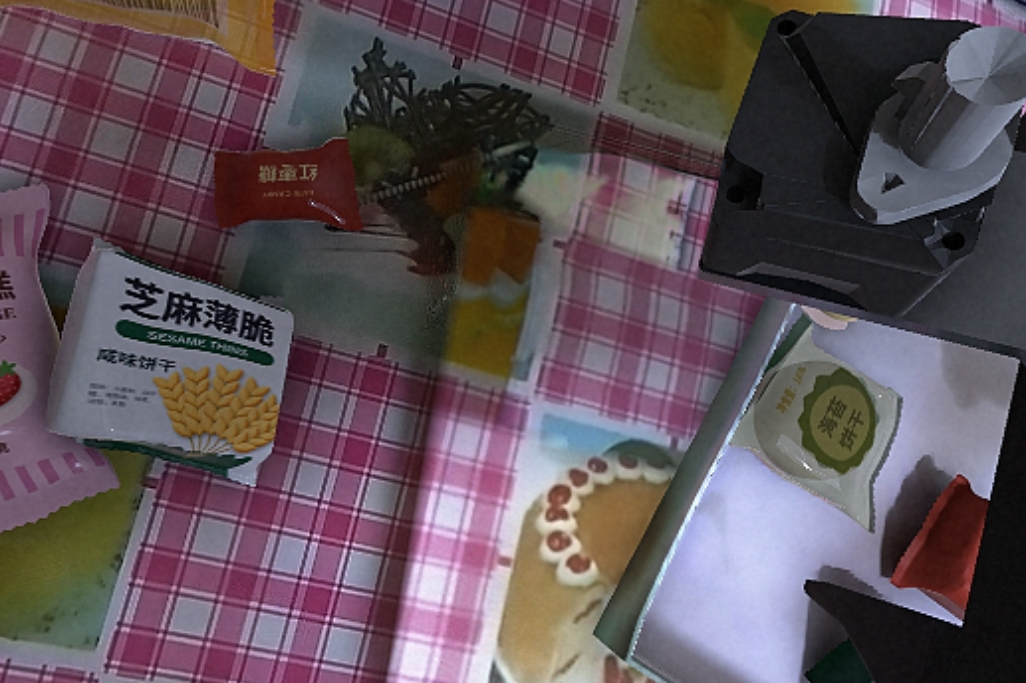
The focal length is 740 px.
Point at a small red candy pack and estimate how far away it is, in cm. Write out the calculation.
Location: (298, 187)
Edges: (214, 192), (355, 183)
Size in pixels = √((355 − 214)² + (192 − 183)²) = 141 px
Physical size ≈ 5.1 cm
Depth = focal length × physical size ÷ size in pixels = 740 × 5.1 ÷ 141 = 26.8 cm
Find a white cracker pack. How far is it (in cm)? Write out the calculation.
Location: (175, 392)
Edges: (150, 456), (195, 278)
Size in pixels = √((195 − 150)² + (456 − 278)²) = 184 px
Physical size ≈ 6.0 cm
Depth = focal length × physical size ÷ size in pixels = 740 × 6.0 ÷ 184 = 24.1 cm
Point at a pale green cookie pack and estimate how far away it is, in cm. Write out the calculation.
Location: (788, 421)
Edges: (797, 486), (865, 375)
Size in pixels = √((865 − 797)² + (486 − 375)²) = 130 px
Physical size ≈ 5.4 cm
Depth = focal length × physical size ÷ size in pixels = 740 × 5.4 ÷ 130 = 30.7 cm
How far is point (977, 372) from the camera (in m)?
0.342
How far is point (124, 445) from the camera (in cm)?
23.5
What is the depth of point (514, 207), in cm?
29.9
